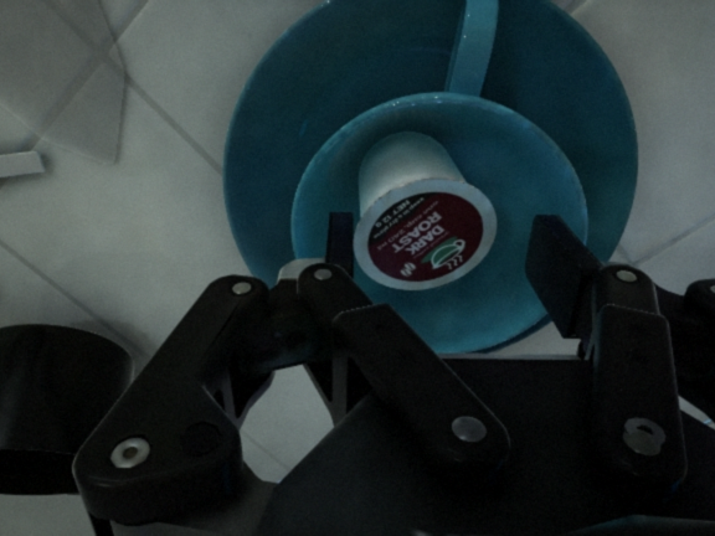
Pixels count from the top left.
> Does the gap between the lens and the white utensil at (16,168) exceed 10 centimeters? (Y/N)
Y.
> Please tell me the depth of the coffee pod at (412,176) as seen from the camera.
17.6 centimeters.
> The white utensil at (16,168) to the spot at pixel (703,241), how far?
30.7 centimeters.
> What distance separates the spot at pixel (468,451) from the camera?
7.3 centimeters.
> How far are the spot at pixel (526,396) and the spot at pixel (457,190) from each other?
9.3 centimeters.
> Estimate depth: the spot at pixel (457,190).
17.2 centimeters.
